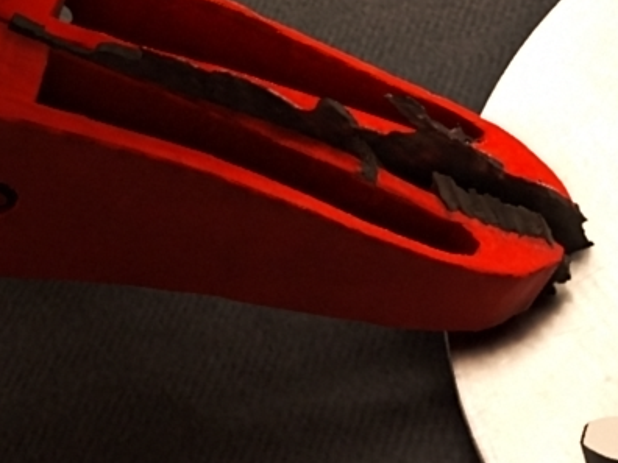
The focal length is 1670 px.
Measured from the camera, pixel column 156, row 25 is 17.9 centimeters away.
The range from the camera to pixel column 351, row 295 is 18.0 centimeters.
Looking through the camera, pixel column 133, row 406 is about 20.5 centimeters away.
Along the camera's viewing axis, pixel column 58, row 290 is 22.0 centimeters out.
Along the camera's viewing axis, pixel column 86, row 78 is 16.9 centimeters out.
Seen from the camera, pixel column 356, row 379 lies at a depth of 19.9 centimeters.
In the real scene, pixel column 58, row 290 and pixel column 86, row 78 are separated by 5.7 centimeters, point to point.
